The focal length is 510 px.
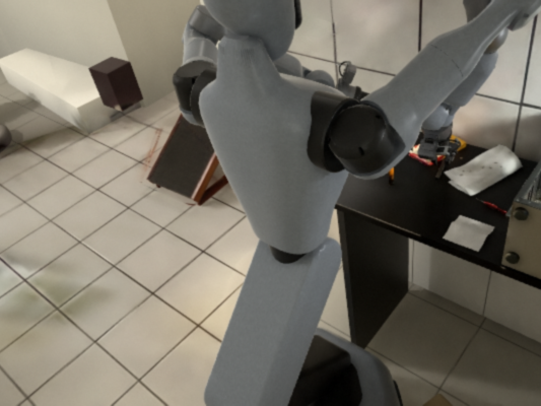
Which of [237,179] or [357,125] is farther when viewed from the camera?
[237,179]

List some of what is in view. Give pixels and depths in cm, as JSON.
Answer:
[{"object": "white paper towel sheet", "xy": [456, 233], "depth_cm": 123.5}]

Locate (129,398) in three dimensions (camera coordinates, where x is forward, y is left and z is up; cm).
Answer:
(194.4, 52.6, -72.9)

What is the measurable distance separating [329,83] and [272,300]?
645 mm

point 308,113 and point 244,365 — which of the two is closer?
point 308,113

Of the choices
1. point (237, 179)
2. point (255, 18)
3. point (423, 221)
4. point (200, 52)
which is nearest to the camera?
point (255, 18)

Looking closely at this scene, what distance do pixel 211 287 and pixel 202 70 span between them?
1.39 metres

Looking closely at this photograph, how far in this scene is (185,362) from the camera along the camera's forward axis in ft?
6.63

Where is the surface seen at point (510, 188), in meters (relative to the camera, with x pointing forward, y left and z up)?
(1.336, -0.633, 0.039)

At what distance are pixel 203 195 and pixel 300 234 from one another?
173.8 centimetres

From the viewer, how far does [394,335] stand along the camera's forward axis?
194.7 centimetres

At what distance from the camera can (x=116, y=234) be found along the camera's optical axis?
269.4cm

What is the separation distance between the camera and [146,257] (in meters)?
2.52

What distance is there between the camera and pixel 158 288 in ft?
7.71

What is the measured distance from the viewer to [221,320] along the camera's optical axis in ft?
7.05

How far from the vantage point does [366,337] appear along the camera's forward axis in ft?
6.24

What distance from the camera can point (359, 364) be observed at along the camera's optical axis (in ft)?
5.11

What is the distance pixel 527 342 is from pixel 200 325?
4.136 feet
